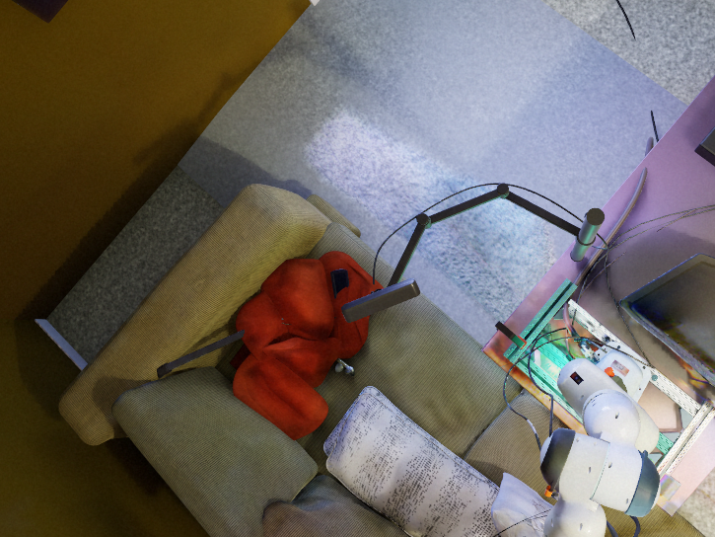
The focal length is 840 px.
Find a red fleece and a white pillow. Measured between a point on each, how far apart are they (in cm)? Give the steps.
Red fleece: pixel (284, 375), depth ≈ 261.1 cm
White pillow: pixel (372, 473), depth ≈ 248.8 cm
Gap in the image plane ≈ 37.7 cm
Depth gap = 261.1 − 248.8 = 12.3 cm
Straight-line distance = √(gap in the image plane² + depth gap²) = √(37.7² + 12.3²) = 39.7 cm
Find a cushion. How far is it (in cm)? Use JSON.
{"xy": [187, 433], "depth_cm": 236.6}
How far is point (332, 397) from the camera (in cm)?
271.1
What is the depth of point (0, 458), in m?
2.371
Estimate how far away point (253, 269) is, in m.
2.533
